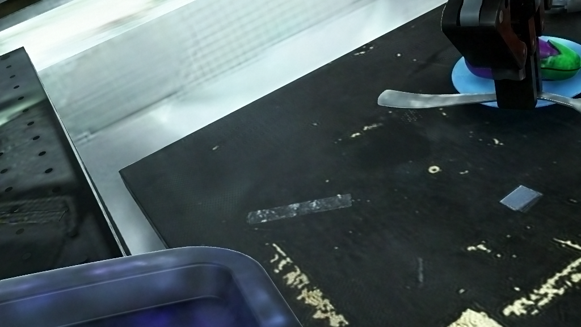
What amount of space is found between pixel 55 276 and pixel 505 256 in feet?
0.760

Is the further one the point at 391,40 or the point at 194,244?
the point at 391,40

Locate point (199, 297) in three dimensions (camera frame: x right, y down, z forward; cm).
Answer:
(-3.8, 5.7, 29.5)

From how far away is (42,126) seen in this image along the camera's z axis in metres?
0.480

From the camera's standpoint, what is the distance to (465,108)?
1.640 ft

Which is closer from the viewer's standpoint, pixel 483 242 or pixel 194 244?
pixel 483 242

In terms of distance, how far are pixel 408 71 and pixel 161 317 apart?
0.342 meters

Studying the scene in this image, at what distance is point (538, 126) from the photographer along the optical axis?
462mm

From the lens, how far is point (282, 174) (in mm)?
492

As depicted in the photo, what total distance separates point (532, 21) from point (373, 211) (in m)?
0.145

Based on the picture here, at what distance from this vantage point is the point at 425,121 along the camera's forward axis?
0.499 m

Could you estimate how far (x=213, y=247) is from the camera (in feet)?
1.016

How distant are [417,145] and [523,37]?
0.127m

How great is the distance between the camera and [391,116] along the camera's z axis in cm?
51.5

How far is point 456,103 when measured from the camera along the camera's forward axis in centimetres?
43.4

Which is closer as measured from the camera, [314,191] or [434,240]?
[434,240]

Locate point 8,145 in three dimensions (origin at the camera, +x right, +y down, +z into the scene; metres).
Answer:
(-0.189, -0.012, 0.470)
